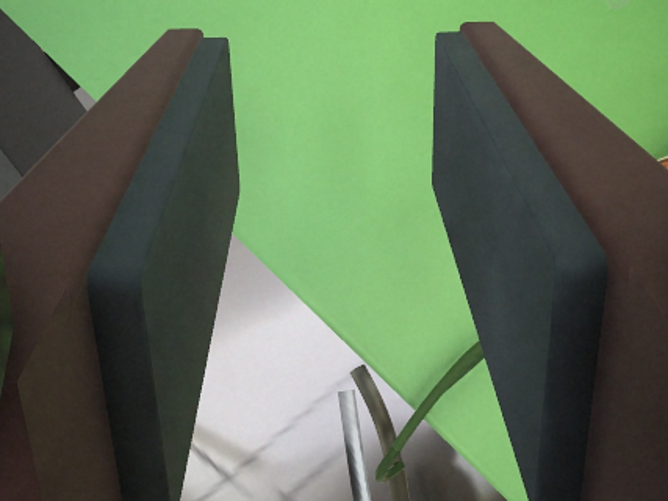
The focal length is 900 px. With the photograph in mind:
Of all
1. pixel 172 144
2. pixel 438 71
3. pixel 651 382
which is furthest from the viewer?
pixel 438 71

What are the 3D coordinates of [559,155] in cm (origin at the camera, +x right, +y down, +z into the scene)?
(1.6, -0.7, 6.5)

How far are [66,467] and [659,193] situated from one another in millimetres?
39

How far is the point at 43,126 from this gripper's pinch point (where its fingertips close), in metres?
0.640

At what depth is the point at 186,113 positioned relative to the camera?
0.078 m

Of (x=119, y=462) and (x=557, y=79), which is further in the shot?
(x=557, y=79)

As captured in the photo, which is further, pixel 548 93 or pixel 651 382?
pixel 548 93

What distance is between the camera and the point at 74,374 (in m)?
0.049

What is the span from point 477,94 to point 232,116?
3.5 cm

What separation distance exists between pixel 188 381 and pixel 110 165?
1.7 centimetres

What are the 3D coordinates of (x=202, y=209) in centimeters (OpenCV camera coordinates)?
(-1.1, -0.4, 7.8)

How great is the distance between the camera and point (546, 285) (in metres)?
0.054

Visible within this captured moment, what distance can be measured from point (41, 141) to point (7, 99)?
1.51 inches

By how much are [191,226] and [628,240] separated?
3.5 cm

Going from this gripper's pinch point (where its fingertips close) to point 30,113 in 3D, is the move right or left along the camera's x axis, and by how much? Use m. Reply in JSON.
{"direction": "left", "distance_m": 0.231}

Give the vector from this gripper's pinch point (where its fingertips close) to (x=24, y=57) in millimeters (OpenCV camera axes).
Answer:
(-252, -141, 634)

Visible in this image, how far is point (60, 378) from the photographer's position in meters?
0.046

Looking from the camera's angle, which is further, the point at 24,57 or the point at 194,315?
the point at 24,57

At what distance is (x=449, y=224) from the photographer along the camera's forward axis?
3.82 inches

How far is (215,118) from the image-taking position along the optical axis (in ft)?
0.292

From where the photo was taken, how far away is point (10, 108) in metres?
0.665

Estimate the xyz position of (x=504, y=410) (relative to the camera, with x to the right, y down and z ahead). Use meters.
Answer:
(0.013, 0.012, 0.069)

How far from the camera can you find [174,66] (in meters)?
0.089

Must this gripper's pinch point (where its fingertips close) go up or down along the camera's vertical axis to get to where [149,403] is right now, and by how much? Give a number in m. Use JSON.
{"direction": "down", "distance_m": 0.025}

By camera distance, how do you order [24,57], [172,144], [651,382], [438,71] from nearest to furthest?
1. [651,382]
2. [172,144]
3. [438,71]
4. [24,57]

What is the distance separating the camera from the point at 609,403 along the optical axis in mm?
52
